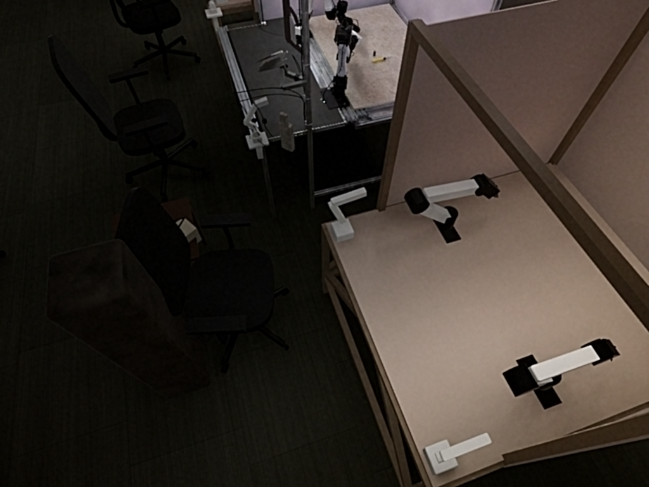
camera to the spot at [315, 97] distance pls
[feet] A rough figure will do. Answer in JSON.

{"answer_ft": 8}

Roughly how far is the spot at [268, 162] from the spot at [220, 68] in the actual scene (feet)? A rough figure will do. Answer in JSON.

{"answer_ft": 5}

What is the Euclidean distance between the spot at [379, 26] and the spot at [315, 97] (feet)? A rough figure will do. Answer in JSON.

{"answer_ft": 3}

